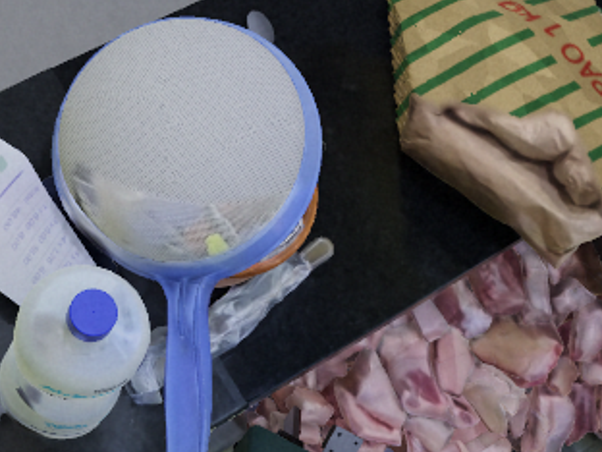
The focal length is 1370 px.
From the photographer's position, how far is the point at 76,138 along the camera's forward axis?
1.03 meters

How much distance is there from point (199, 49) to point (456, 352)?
1.497ft

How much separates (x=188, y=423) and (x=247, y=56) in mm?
279

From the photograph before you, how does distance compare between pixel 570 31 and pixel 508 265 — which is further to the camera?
pixel 508 265

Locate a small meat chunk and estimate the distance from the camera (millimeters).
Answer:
(321, 408), 1299 millimeters

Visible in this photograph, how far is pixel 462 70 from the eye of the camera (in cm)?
121.1

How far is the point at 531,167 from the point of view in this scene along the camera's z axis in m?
1.19

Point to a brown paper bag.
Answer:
(502, 97)

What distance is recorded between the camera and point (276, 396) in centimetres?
134.4

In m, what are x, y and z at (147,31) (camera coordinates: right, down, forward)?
(-0.119, -0.150, 1.053)

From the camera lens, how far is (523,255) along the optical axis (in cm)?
139.0

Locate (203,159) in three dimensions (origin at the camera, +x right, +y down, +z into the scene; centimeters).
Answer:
(-7.2, -4.9, 100.5)

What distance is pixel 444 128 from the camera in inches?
47.26

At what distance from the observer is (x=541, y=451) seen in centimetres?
132.8

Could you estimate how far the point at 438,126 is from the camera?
3.940 ft

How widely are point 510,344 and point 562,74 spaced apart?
0.879 ft

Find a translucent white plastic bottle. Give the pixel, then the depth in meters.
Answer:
(72, 391), 0.899 meters

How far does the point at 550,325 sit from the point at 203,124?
50.5cm

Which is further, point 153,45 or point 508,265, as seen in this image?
point 508,265

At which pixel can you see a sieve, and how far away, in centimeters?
(178, 99), 101.3 centimeters

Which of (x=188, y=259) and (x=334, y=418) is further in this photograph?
(x=334, y=418)
